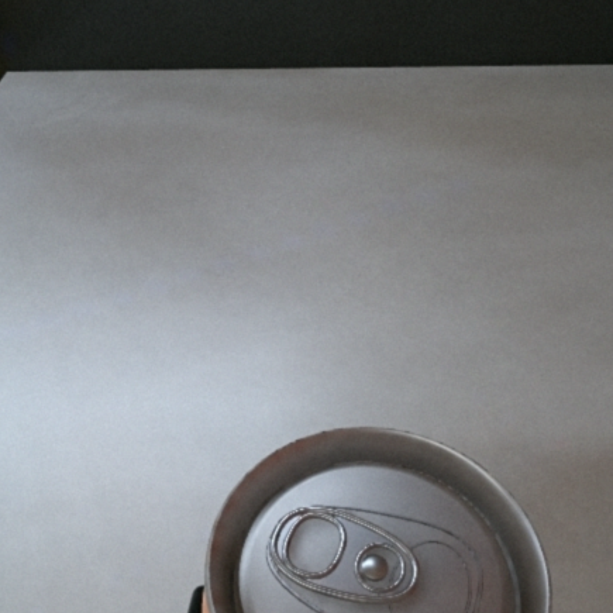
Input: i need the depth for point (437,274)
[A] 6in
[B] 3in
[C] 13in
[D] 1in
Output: C
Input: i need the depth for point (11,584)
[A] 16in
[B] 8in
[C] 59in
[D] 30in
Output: B
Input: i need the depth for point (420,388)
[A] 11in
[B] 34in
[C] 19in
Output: A
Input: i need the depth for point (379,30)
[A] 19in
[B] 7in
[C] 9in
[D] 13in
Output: A
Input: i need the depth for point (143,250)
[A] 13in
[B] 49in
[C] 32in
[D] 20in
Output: A
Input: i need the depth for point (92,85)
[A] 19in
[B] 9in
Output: A
